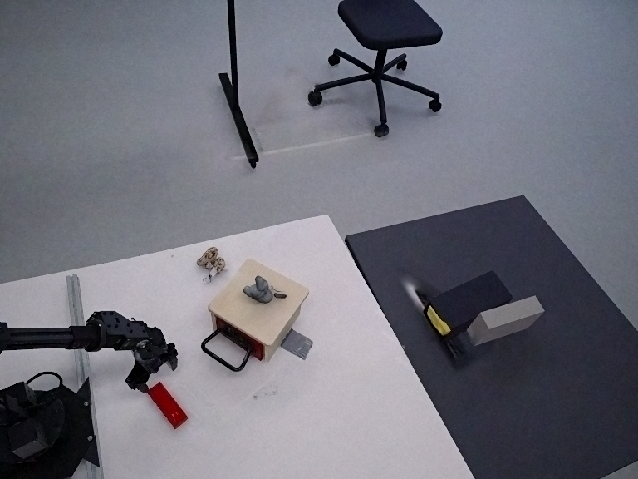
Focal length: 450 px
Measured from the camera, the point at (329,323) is 1.013 metres away.
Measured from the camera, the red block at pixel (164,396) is 0.864 metres away.
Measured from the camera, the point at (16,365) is 0.886 metres away.
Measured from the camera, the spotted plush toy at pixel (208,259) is 1.051 metres away.
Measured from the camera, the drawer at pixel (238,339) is 0.912 metres away.
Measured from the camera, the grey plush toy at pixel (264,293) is 0.890 metres away.
